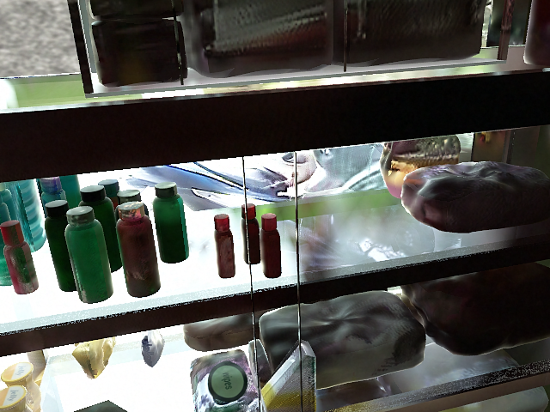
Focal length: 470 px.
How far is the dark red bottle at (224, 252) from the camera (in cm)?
55.7
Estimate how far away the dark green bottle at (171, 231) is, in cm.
59.0
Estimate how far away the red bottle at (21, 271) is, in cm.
55.3
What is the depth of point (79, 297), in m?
0.515
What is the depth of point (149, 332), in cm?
74.3
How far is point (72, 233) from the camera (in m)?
0.482
